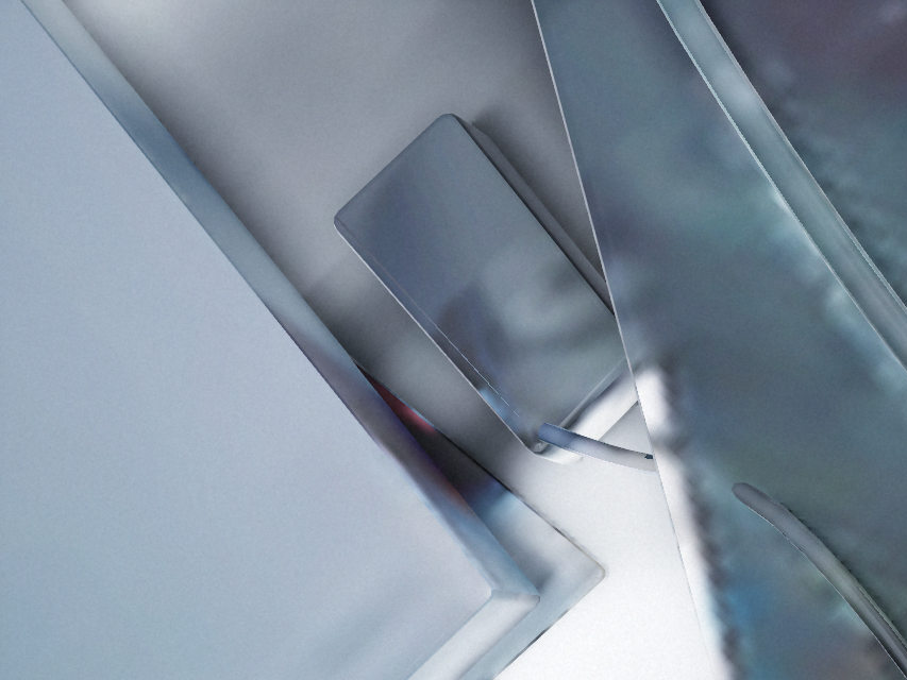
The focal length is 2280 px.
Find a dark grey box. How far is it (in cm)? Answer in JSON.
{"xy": [521, 359], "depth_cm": 39.8}
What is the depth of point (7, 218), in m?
0.425
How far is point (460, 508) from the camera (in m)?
0.408
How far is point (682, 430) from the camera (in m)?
0.366
